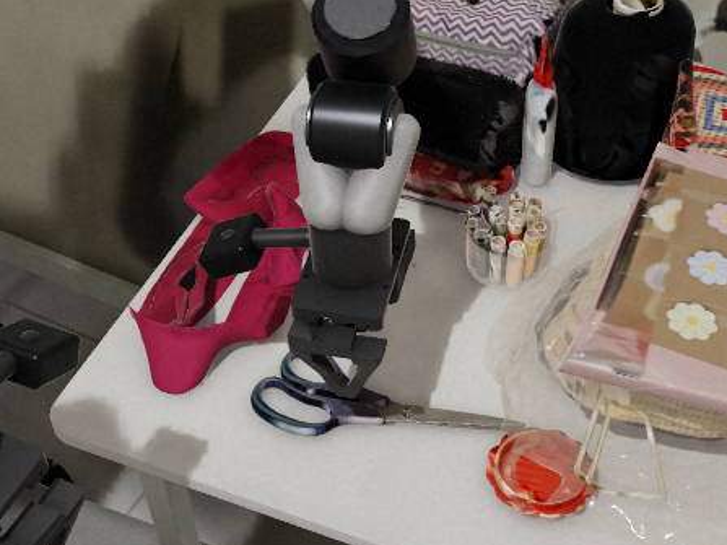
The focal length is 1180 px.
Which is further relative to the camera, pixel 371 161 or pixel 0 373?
pixel 371 161

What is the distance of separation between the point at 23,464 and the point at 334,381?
0.935 ft

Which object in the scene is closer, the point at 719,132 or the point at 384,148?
the point at 384,148

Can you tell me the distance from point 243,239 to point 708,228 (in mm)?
353

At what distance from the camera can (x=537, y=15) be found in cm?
111.7

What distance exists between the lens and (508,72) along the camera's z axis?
1.14m

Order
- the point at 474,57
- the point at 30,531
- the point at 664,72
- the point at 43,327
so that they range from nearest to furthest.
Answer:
the point at 30,531, the point at 43,327, the point at 664,72, the point at 474,57

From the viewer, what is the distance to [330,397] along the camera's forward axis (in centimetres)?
95.7

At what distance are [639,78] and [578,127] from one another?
0.251ft

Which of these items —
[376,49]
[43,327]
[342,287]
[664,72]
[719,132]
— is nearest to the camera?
[43,327]

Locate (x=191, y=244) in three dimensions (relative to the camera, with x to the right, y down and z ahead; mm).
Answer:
(-160, -26, 1095)

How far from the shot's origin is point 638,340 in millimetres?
819

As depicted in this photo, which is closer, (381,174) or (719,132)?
(381,174)

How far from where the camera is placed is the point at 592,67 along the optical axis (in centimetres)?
105.4

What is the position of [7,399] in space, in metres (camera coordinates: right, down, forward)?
(-0.588, 0.209, 1.934)

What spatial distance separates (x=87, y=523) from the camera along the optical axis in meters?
1.52

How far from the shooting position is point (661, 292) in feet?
2.79

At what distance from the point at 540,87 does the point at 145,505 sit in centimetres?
100.0

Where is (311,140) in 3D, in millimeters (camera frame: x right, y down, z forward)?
(-34, -85, 765)

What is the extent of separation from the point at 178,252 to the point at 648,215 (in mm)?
429

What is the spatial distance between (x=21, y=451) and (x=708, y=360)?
1.492ft

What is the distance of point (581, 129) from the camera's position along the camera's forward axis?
3.595ft

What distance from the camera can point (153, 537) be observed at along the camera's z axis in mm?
1497
